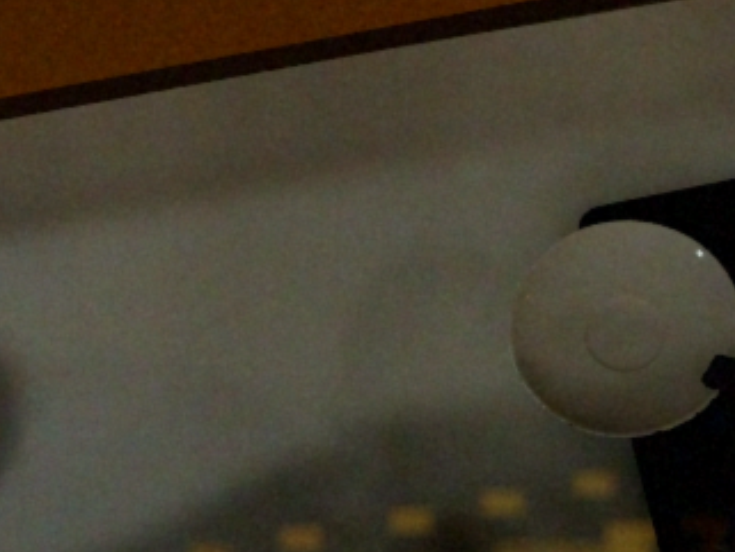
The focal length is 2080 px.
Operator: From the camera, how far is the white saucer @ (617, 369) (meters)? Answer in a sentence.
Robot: The distance from the camera to the white saucer @ (617, 369) is 1.31 metres.
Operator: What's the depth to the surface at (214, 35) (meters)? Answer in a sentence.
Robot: From the look of it, the surface at (214, 35) is 0.86 metres from the camera.
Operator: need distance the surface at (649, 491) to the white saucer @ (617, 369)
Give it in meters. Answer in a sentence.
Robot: The surface at (649, 491) and the white saucer @ (617, 369) sit about 0.08 metres from each other.
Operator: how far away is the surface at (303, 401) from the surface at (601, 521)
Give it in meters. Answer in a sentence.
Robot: The segment joining the surface at (601, 521) and the surface at (303, 401) has a length of 0.21 metres.
